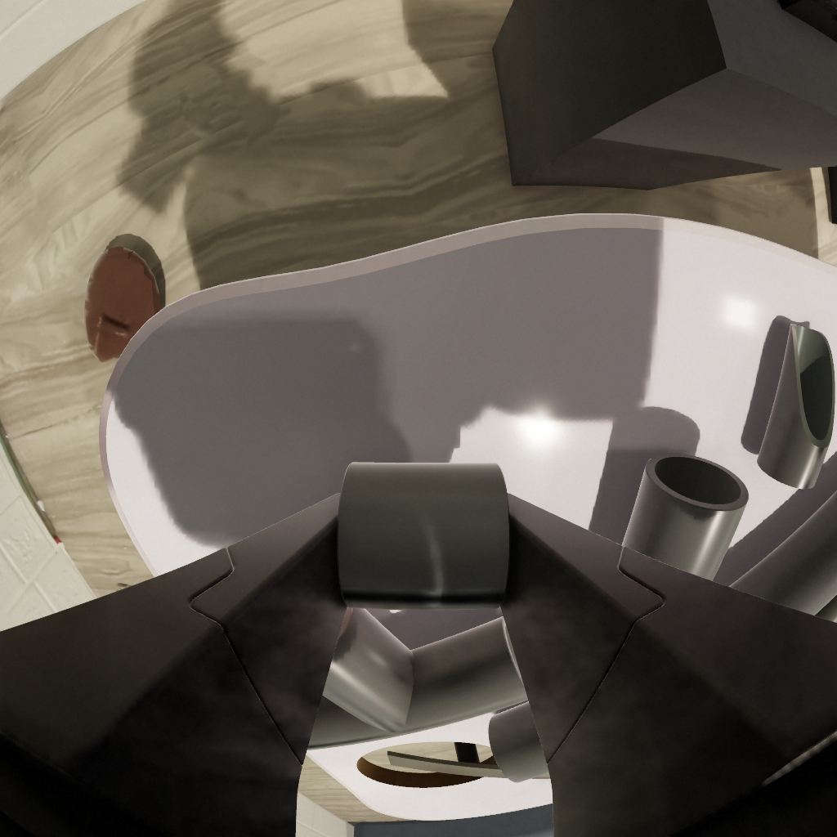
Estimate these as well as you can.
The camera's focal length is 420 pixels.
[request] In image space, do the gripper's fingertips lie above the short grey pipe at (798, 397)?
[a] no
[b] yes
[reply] a
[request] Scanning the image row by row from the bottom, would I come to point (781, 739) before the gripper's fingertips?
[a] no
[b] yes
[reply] b
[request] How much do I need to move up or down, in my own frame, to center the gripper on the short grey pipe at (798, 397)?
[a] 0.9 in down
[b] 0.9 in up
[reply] b
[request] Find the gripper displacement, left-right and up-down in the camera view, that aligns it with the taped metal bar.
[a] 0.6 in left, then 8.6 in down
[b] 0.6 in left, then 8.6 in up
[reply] a
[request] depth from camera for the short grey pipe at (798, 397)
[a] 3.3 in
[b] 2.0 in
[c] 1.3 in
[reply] a
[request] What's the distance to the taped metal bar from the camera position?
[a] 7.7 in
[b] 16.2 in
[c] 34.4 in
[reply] a
